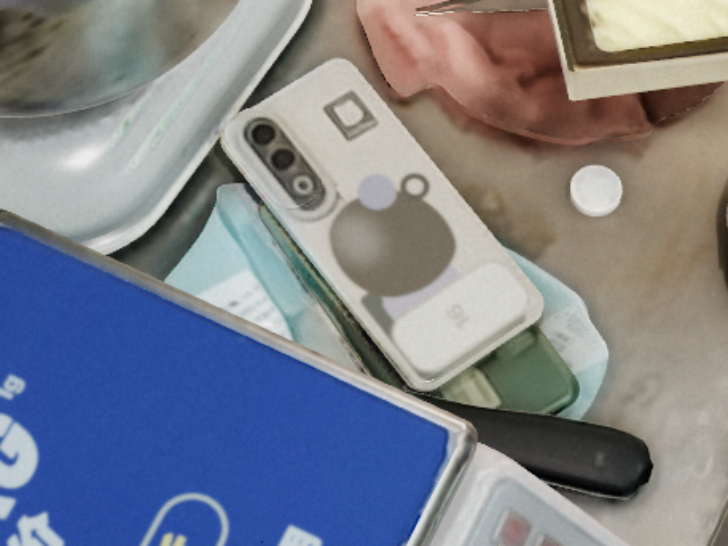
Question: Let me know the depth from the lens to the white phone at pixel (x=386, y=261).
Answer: 46.4 inches.

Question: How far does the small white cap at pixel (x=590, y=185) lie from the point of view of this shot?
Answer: 47.9 inches.

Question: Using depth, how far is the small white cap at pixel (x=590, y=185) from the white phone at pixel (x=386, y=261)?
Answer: 4.3 inches.

